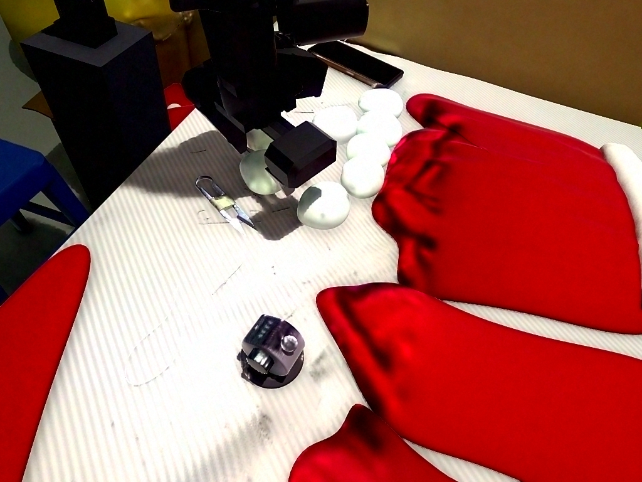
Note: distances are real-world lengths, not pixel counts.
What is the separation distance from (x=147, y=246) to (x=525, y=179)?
0.46 m

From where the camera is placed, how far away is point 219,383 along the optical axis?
0.33 metres

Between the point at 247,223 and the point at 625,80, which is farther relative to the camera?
the point at 625,80

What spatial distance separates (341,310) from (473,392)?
0.448 ft

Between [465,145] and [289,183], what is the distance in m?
0.29

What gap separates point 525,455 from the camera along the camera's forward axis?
31.8cm

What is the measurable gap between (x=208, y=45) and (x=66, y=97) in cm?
49.1

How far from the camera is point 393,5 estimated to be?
68.9 cm

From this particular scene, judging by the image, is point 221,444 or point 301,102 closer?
point 221,444

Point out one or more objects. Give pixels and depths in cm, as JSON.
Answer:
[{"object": "white cotton ball", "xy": [335, 208], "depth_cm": 42.1}, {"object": "metal thread snips", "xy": [224, 203], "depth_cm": 44.7}]

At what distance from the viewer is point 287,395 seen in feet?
1.08

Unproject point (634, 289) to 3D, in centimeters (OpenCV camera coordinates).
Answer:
(35.0, 5.3, 43.2)

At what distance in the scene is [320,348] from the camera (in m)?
0.36

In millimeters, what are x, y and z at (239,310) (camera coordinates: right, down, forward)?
(-78, 67, 374)

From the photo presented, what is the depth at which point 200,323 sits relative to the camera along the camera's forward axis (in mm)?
361

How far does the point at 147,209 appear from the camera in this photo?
434mm

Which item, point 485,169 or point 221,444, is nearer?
point 221,444

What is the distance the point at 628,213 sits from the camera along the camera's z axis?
50.9 cm
